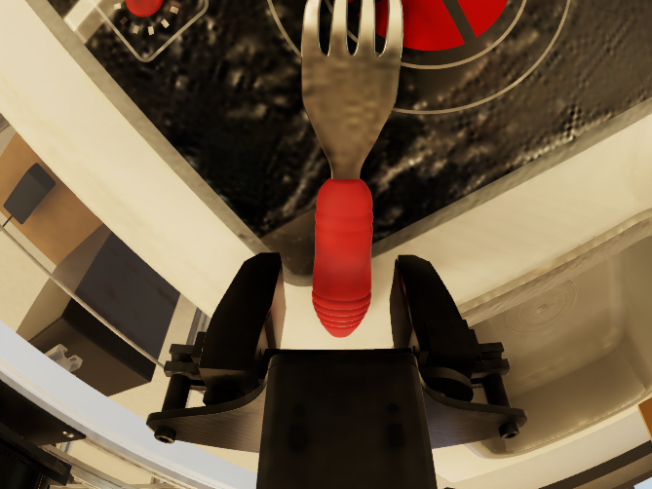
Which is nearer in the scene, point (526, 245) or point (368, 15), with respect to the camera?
point (368, 15)

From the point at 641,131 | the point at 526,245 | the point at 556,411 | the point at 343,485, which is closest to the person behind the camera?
the point at 343,485

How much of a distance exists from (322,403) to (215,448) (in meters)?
1.82

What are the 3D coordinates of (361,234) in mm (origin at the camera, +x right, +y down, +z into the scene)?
(11, -3, 127)

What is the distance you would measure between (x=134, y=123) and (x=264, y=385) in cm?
9.3

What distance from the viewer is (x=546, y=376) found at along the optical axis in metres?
0.34

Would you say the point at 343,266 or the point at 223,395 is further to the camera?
the point at 343,266

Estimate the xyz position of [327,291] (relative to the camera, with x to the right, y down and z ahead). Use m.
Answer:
(0.001, 0.017, 0.146)

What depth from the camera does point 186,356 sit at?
0.364ft

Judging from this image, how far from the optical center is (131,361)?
498 millimetres

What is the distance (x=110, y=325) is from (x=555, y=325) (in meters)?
0.32

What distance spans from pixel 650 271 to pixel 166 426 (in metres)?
0.27

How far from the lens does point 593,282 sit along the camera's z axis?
0.26 m

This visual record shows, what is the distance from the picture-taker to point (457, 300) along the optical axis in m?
0.17

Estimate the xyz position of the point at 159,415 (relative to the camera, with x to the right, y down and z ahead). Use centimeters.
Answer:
(-4.2, 4.4, 9.0)

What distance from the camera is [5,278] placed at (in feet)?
3.08

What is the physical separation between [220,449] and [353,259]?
5.853ft

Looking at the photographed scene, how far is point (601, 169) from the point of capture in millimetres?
130

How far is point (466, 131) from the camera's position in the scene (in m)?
0.12

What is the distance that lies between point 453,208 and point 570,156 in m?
0.05

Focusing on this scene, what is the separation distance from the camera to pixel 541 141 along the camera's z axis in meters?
0.12

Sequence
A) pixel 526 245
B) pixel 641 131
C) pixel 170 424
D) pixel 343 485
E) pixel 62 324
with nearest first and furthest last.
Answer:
pixel 343 485 → pixel 170 424 → pixel 641 131 → pixel 526 245 → pixel 62 324

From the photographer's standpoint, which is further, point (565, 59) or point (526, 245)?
point (526, 245)
